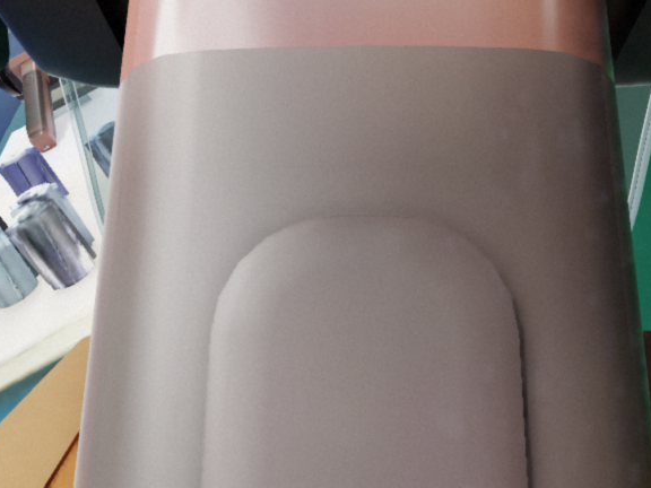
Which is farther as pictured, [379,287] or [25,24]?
[25,24]

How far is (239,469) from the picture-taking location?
0.121 feet

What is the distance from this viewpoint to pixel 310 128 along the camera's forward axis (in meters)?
0.043

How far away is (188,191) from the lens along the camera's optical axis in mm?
43

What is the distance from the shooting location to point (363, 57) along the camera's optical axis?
0.145ft

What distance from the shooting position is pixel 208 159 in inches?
1.70

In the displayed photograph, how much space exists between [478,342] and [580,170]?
0.011 meters

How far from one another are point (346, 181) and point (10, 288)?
0.759 m

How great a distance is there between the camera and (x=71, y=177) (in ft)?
3.371

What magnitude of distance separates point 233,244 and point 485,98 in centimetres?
1.5

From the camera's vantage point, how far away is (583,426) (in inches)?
1.50

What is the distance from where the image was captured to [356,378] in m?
0.038

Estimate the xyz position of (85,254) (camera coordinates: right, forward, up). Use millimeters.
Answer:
(-208, 725, -9)

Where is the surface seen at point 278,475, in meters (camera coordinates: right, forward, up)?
(-0.002, 0.037, -0.010)

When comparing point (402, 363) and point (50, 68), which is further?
point (50, 68)
